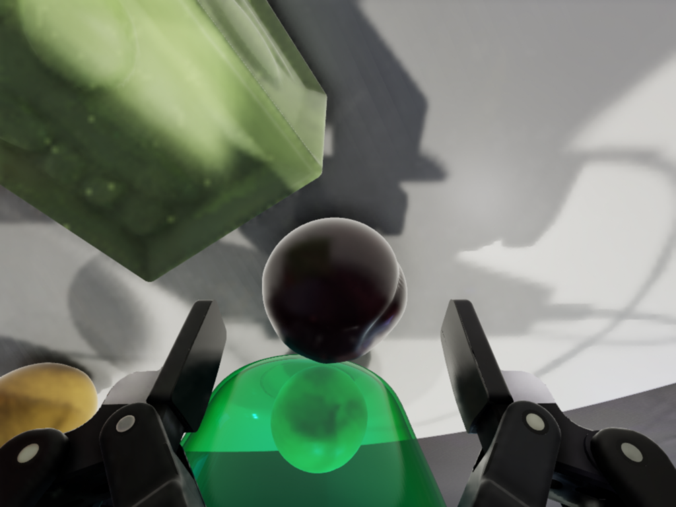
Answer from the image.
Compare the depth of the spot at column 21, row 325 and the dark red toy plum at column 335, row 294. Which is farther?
spot at column 21, row 325
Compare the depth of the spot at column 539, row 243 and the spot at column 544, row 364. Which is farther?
spot at column 544, row 364
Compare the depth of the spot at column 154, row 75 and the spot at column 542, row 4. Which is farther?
spot at column 542, row 4
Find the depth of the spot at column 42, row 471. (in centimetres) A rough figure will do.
7
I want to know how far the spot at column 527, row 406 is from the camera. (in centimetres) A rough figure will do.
8
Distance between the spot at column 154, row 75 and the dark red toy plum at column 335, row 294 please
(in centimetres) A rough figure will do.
7
